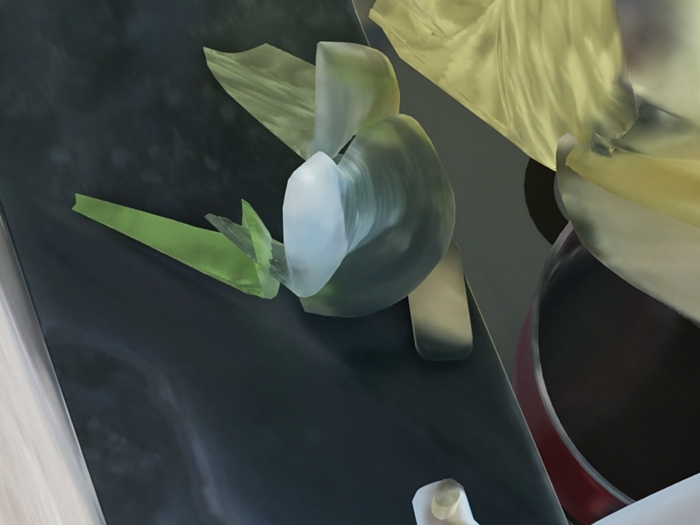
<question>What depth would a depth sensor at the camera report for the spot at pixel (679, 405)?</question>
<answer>85.8 cm.</answer>
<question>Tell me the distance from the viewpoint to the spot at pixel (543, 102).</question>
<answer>76.3 cm.</answer>
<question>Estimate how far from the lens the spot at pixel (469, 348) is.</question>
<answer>75.7 cm.</answer>
